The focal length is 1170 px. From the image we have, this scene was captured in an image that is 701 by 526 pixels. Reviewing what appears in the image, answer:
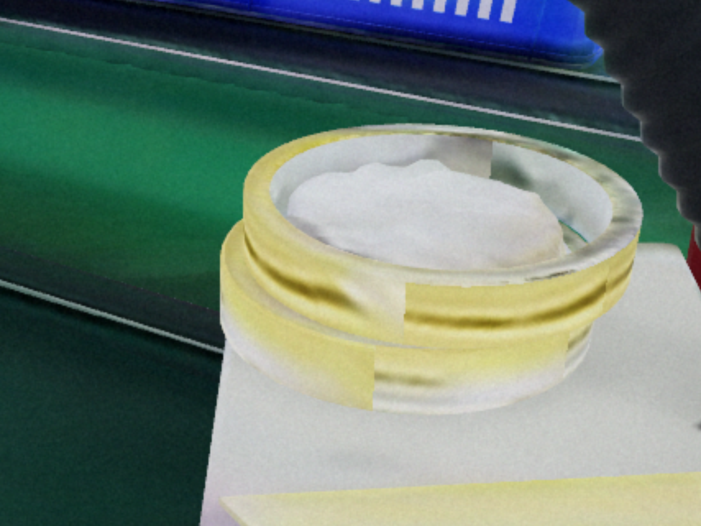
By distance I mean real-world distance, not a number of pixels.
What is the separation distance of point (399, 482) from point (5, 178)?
1.580 feet

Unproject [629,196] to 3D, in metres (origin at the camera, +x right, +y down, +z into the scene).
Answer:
(0.069, -0.016, 0.295)

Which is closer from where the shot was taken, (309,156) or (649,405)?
(649,405)

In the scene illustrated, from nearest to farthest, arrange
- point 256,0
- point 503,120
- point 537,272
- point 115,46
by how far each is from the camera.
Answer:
point 537,272
point 503,120
point 256,0
point 115,46

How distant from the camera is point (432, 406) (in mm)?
269

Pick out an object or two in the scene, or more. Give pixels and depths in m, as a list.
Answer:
- yellow tape roll (481, 375): 0.268 m

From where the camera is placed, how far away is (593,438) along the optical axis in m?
0.27

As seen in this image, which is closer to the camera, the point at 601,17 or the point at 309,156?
the point at 601,17

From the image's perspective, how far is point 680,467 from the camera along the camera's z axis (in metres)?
0.26

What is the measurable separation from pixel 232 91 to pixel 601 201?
541mm

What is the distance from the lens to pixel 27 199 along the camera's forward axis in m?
0.65

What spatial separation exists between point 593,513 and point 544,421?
0.119ft

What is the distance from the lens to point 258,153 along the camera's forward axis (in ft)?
2.35

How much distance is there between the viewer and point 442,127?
332 mm

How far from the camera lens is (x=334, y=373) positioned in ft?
0.88

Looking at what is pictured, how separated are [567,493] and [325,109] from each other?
0.57m

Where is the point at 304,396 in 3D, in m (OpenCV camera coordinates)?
(-0.011, 0.032, 0.275)

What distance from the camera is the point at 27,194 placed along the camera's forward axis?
2.138ft
